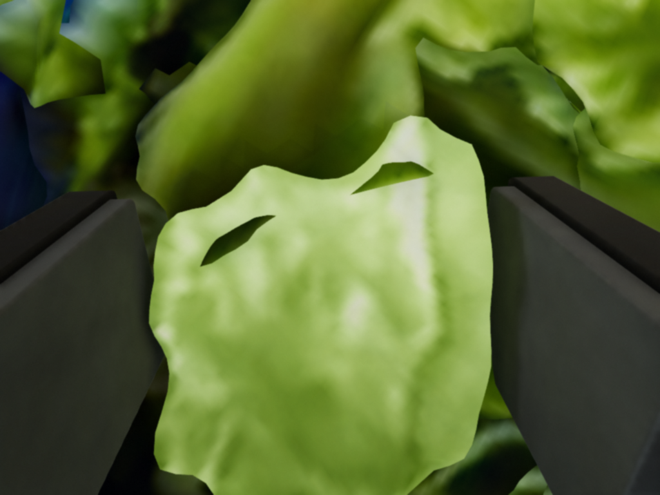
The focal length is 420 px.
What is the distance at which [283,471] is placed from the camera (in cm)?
5.7

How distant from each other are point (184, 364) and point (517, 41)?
7.0 centimetres

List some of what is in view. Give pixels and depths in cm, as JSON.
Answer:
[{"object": "lettuce leaf", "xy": [397, 314], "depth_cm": 5.9}]

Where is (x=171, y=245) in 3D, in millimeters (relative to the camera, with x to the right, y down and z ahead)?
(-23, 0, 61)

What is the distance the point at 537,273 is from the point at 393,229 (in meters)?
0.020

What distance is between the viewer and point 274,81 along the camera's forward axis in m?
0.065

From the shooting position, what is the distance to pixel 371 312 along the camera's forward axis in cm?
6.1

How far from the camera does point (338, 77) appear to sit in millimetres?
65

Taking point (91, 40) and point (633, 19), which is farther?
point (91, 40)

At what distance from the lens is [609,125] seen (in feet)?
0.193

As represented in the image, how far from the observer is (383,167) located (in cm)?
5.8

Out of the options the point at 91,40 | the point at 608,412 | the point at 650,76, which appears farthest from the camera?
the point at 91,40

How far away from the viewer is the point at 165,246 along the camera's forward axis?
0.201 feet

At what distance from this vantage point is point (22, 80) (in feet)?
0.268

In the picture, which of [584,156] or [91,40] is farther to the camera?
[91,40]

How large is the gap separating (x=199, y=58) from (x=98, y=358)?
78 millimetres

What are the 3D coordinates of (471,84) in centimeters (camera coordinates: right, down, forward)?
(2.4, -2.7, 7.1)

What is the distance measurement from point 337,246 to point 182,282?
0.024 meters
